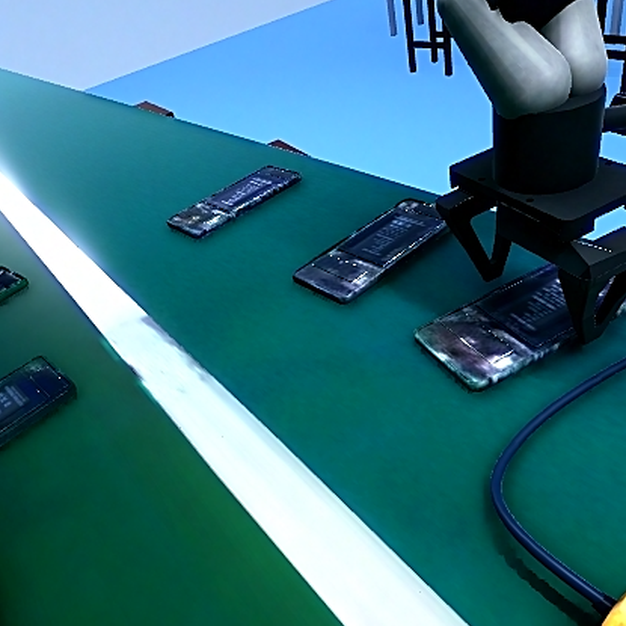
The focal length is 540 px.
Could you estimate how far the dark power cord at x=586, y=592 is from the camera (inches)? Return JSON.
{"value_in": 8.7}

How far does point x=189, y=459 lie from the point of view of this shot (inches)? Return JSON.
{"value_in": 13.6}

the camera and point x=83, y=219 less than 70 inches apart? Return JSON.
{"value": true}

Please tell me the depth of point x=337, y=456 as seen from the camera. (in inches) Return JSON.
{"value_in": 13.0}

How far from the camera would you say point x=415, y=383 is (inches)? Return JSON.
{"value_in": 14.3}

In this photo, does point x=249, y=376 lie less than 10 inches from the point the shot was taken from? Return JSON.
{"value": false}

The dark power cord at x=586, y=592 to point x=83, y=219, how far (inches)? Return JSON.
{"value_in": 27.3}

